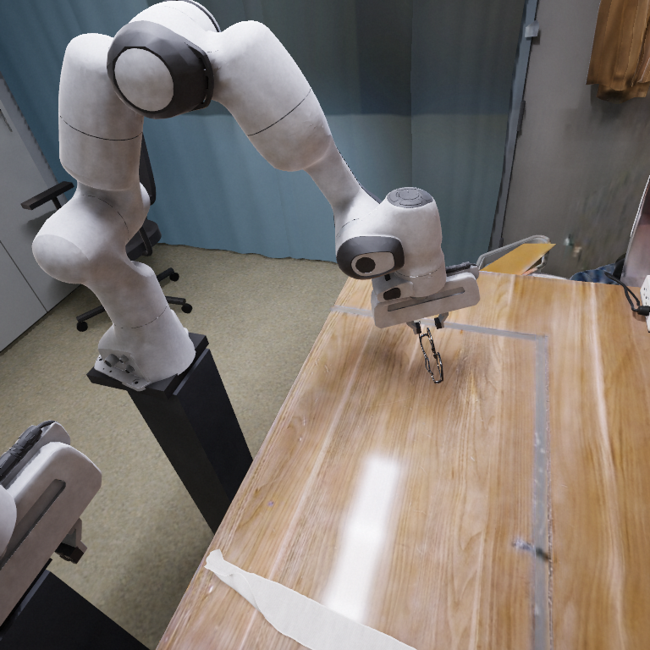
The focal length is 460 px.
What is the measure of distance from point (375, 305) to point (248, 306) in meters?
1.821

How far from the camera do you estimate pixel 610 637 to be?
57.3 centimetres

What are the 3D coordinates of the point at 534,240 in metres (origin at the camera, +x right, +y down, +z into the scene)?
(0.939, -0.377, 2.078)

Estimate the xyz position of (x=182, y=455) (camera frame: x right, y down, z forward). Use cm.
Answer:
(-35.6, 32.7, 115.9)

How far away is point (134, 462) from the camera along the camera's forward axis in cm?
189.8

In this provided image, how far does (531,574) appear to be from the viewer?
0.636 metres

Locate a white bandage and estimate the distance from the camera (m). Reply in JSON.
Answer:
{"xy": [305, 626], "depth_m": 0.618}

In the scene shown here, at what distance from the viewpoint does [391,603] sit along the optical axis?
62.8 centimetres

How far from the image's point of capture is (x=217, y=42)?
56.9cm

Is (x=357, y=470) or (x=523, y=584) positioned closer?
(x=523, y=584)

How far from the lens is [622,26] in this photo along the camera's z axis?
1.587 metres

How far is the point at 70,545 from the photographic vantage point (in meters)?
0.407

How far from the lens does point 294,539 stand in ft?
2.325

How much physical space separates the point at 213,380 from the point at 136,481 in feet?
3.292

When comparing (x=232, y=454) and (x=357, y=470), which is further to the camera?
(x=232, y=454)

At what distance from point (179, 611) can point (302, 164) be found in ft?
2.149

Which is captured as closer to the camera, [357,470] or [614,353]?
[357,470]

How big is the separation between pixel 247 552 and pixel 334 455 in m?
0.208

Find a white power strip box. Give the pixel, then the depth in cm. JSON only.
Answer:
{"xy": [642, 310], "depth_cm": 95.1}
